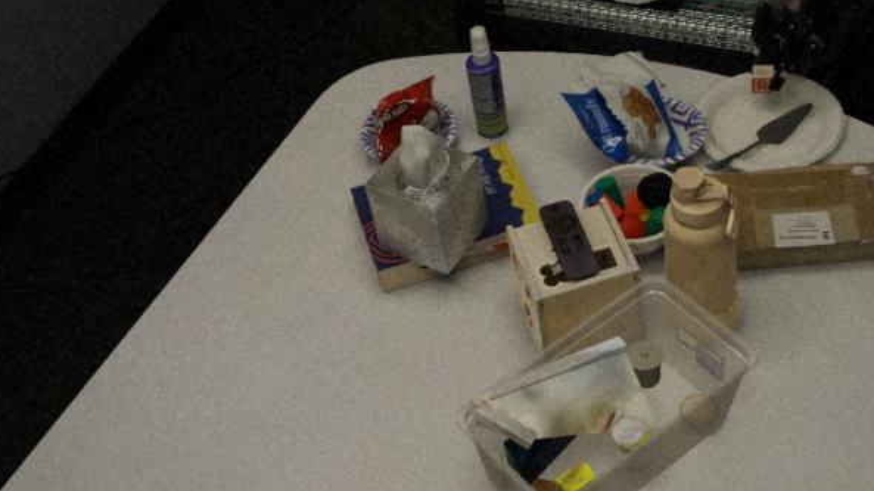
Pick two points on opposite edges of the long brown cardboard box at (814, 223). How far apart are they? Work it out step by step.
Actual span ≈ 13.6 cm
Edges: (810, 165), (818, 263)
Span in pixels = √((818 − 810)² + (263 − 165)²) = 98 px
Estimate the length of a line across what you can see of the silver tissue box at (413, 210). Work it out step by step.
Actual span ≈ 15.7 cm
Edges: (373, 218), (484, 198)
Span in pixels = √((484 − 373)² + (218 − 198)²) = 113 px
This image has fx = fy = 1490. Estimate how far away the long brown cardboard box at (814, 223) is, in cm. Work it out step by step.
Distance from the camera = focal length × actual span ÷ span in pixels = 1490 × 13.6 ÷ 98 = 206.8 cm
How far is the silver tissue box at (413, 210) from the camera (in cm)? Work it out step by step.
Distance from the camera = focal length × actual span ÷ span in pixels = 1490 × 15.7 ÷ 113 = 207.0 cm
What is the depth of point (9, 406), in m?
3.045
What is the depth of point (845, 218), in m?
2.018
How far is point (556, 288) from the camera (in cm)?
189.2
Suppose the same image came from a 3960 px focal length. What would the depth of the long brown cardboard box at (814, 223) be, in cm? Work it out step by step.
Distance from the camera = focal length × actual span ÷ span in pixels = 3960 × 13.6 ÷ 98 = 549.6 cm
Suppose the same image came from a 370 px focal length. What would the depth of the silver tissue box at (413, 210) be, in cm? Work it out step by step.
Distance from the camera = focal length × actual span ÷ span in pixels = 370 × 15.7 ÷ 113 = 51.4 cm
